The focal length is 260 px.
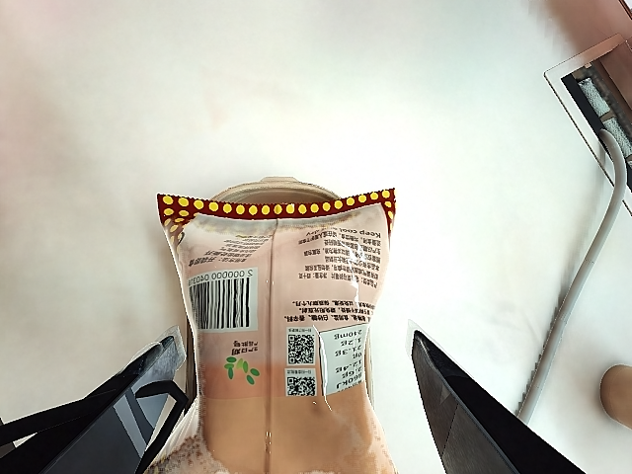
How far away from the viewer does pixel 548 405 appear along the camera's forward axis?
234mm

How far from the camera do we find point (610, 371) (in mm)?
243

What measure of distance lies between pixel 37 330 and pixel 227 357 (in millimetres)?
186

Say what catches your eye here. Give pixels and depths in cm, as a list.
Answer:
- grey cable (615, 147): 26.4 cm

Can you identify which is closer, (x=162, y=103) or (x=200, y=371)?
(x=200, y=371)

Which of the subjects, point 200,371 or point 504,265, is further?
point 504,265

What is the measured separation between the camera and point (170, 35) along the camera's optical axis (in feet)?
0.742

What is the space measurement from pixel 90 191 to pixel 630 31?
582mm

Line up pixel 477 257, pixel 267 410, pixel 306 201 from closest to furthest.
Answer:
pixel 267 410
pixel 306 201
pixel 477 257

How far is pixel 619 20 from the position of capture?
30.2 centimetres

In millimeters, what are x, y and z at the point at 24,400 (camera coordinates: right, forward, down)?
(-201, 181, 113)

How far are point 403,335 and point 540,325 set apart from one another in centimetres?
13.4

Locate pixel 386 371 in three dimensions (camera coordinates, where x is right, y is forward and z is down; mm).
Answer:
(58, 217, 112)

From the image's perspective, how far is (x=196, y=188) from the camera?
214 millimetres

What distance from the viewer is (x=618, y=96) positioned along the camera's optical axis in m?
0.316

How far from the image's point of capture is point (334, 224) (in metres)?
0.138

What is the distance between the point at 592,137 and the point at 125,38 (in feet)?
1.495

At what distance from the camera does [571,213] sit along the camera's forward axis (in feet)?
0.857
